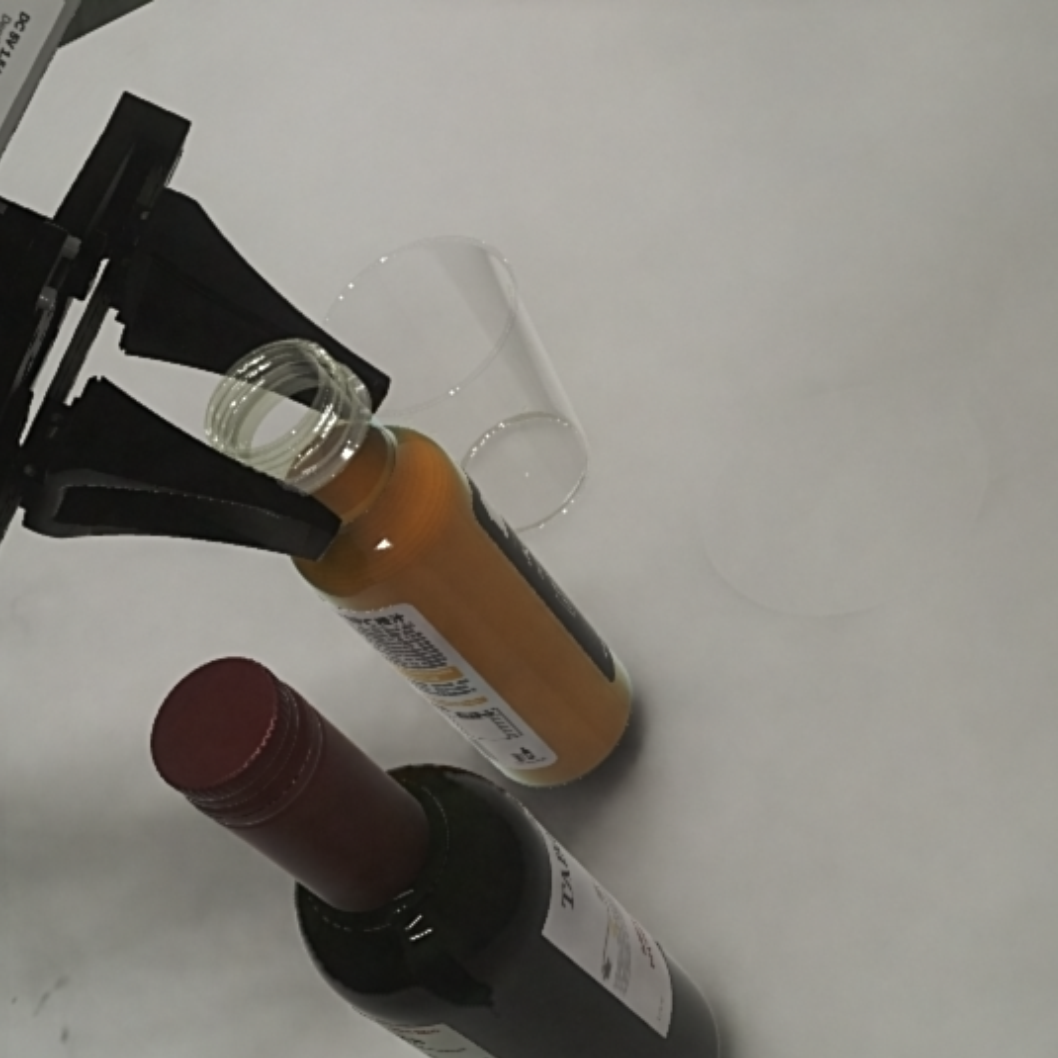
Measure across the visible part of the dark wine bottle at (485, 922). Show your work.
True span ≈ 5.9 cm
Endpoints: (382, 1026), (562, 846)
Span in the image = √((562 - 382)² + (1026 - 846)²) = 255 px
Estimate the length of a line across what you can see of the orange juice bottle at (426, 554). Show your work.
True span ≈ 5.2 cm
Endpoints: (353, 628), (485, 496)
Span in the image = √((485 - 353)² + (628 - 496)²) = 187 px
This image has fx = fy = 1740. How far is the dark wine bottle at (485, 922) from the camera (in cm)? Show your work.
Distance from the camera = focal length × true span / span in the image = 1740 × 5.9 / 255 = 40.3 cm
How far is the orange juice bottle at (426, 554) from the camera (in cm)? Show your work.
Distance from the camera = focal length × true span / span in the image = 1740 × 5.2 / 187 = 48.4 cm
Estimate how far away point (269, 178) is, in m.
0.80
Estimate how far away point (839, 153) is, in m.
0.68
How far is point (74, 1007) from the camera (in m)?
0.61
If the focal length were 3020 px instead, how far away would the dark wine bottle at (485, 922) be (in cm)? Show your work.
Distance from the camera = focal length × true span / span in the image = 3020 × 5.9 / 255 = 69.9 cm
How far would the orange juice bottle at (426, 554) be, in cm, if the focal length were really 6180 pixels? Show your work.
Distance from the camera = focal length × true span / span in the image = 6180 × 5.2 / 187 = 171.9 cm
